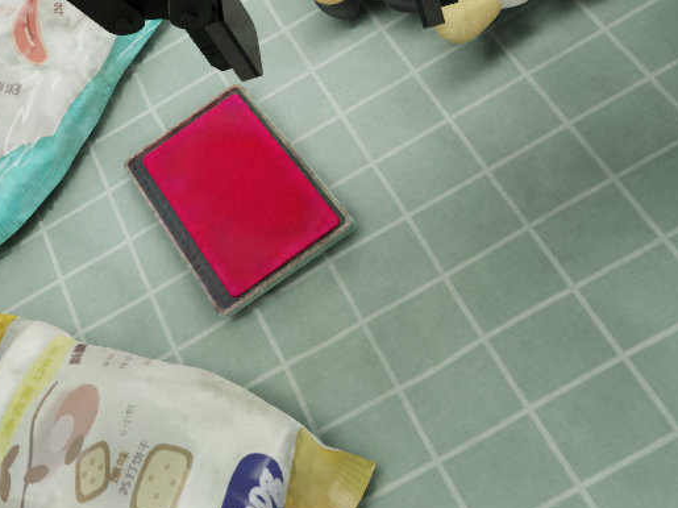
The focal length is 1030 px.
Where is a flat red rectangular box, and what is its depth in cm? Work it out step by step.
Position in the image: (228, 241)
Edge pixels: (172, 242), (299, 152)
Apparent size = √((299 - 172)² + (242 - 152)²) = 156 px
Real size ≈ 8.5 cm
Distance = focal length × real size / apparent size = 1030 × 8.5 / 156 = 56.1 cm
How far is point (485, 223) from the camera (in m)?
0.512
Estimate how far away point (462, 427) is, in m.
0.465
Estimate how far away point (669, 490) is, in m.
0.421
